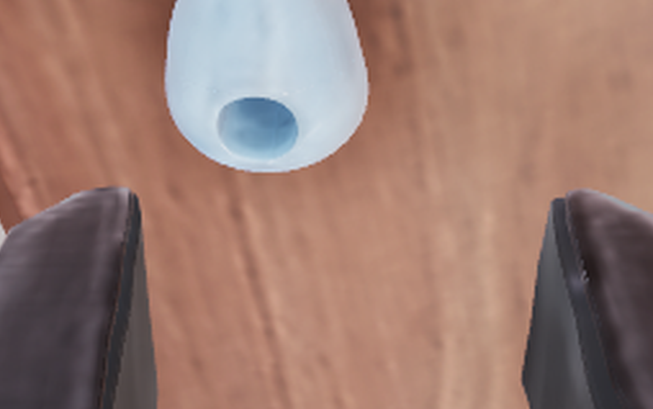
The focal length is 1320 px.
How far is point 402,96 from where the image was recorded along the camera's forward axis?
0.541 feet

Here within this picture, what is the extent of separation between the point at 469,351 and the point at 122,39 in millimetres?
68

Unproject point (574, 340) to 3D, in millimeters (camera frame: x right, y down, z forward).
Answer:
(19, 11, 103)

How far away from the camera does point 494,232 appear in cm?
17.7

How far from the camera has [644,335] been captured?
0.100m

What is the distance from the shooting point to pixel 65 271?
4.21 inches

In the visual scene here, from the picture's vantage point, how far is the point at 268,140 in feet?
0.498

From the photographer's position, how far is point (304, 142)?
14.8 centimetres

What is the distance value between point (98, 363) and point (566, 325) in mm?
37

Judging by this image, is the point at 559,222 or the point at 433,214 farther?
the point at 433,214

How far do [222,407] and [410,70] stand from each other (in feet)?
0.226

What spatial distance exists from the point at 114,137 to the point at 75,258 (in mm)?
67

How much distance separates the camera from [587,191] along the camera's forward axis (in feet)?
0.380

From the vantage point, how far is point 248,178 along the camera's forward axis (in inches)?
6.91

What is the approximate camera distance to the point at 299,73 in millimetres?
142

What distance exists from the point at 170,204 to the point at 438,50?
0.145 ft

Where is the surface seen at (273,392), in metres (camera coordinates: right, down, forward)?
(-0.008, 0.029, 0.201)

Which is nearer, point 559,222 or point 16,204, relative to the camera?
point 559,222

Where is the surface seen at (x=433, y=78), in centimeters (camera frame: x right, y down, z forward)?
(1.3, -1.6, 16.3)
